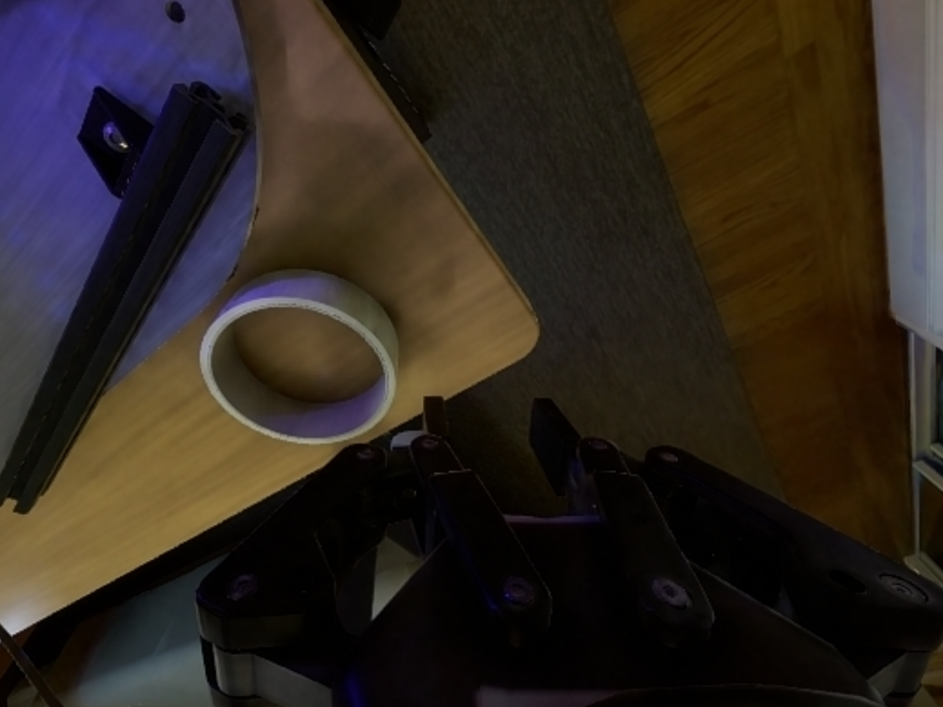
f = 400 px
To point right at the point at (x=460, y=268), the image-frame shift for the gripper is up.
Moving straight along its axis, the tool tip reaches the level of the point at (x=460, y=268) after 0.02 m.
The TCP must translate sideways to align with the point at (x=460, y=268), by 0.01 m left.
